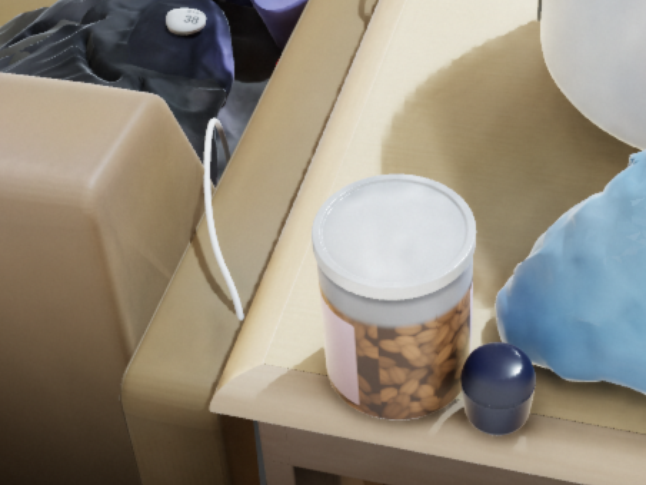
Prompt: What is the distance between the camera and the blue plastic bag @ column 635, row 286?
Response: 77.5 cm

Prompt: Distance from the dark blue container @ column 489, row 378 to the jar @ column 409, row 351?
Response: 4.6 cm

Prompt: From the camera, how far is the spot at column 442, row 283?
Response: 75.3 cm

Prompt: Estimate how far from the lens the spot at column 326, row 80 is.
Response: 117.7 cm

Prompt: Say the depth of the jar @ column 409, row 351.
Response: 78.3 cm

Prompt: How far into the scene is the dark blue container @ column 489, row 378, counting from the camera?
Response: 78.5 cm

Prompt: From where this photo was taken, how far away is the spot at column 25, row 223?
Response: 89.9 cm

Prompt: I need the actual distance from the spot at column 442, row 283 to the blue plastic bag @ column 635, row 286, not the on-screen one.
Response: 10.8 cm

